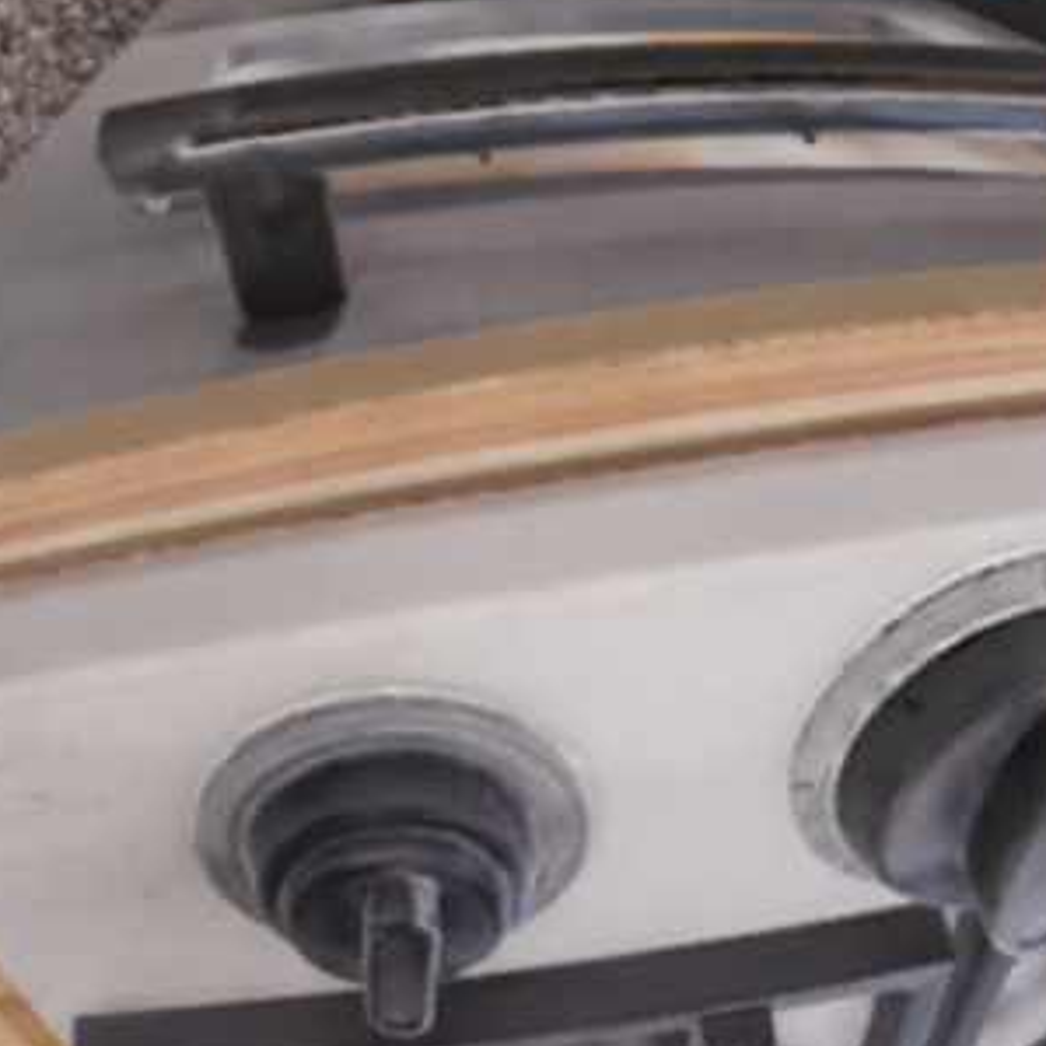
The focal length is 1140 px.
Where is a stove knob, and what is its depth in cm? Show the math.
Position in the image: (330, 876)
Endpoints: (297, 776), (496, 950)
Span in the image = √((496 − 297)² + (950 − 776)²) = 264 px
Physical span ≈ 3.1 cm
Depth = focal length × physical span ÷ span in the image = 1140 × 3.1 ÷ 264 = 13.4 cm
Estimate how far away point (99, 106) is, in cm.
29.3
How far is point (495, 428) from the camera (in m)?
0.115
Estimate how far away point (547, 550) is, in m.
0.114
